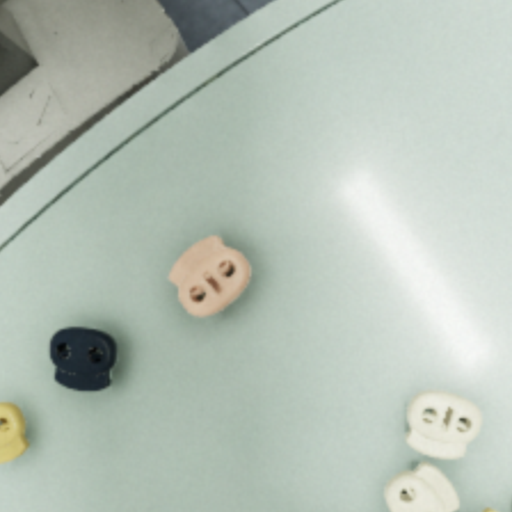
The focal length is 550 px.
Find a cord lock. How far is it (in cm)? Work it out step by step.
Pixel: (204, 275)
Endpoints: (181, 303), (235, 250)
Apparent span = sqrt((235 - 181)**2 + (303 - 250)**2) = 76 px
Physical span ~ 1.9 cm
Depth = focal length * physical span / apparent span = 550 * 1.9 / 76 = 13.8 cm
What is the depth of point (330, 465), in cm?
14.2
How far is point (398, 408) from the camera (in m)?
0.14
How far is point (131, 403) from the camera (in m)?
0.14
